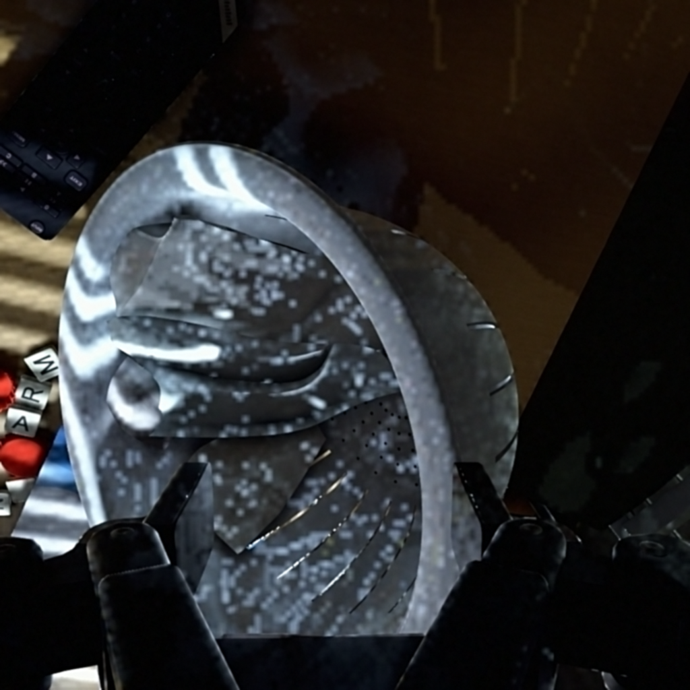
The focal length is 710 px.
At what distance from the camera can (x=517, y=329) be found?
48.8 cm

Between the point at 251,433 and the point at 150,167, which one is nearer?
the point at 150,167

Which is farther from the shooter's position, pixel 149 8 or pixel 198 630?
pixel 149 8

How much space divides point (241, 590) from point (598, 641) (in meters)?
0.30

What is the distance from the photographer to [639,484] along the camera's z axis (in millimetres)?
923

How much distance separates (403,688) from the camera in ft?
0.25

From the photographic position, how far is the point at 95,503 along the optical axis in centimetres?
39.8

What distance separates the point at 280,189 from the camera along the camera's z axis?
0.851ft

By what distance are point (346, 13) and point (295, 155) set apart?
3.13 inches

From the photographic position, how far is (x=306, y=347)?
1.408ft

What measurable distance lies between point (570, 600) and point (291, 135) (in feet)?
1.09

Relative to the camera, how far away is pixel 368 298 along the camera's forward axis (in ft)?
0.79

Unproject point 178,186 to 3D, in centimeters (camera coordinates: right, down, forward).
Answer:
(-7.1, -6.7, 30.4)

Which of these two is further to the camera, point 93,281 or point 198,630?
point 93,281

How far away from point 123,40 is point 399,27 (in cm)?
14.5

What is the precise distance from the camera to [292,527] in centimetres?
43.6

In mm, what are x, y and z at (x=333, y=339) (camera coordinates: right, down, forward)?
(-7, -4, 437)
